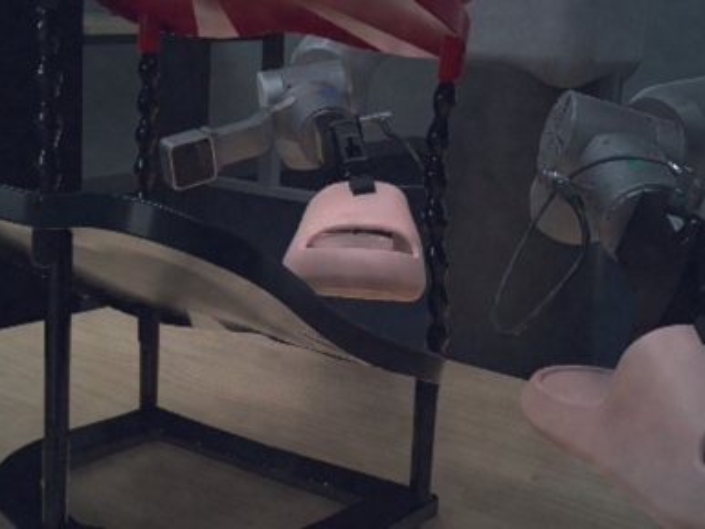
So how far is the point at <160, 384> from the pink slipper near <362, 265> in m?
0.257 m
Determine whether the pink slipper near <362, 265> is positioned at a distance of less than 0.6 m from the camera.
no
Tell me how far into the scene the point at <160, 384> sits, measured from the camera. Give it in m.
1.126 m
For this photo, is the point at <333, 320> or the point at <307, 41> closer to the camera?
the point at <333, 320>
How much depth separates the point at <199, 10> from the point at <478, 294> in m?
0.350 m
What depth would a depth sensor at the camera report for the point at <463, 269> in m?
1.272 m
Quick one: depth of the point at <529, 357> in m?
1.266 m
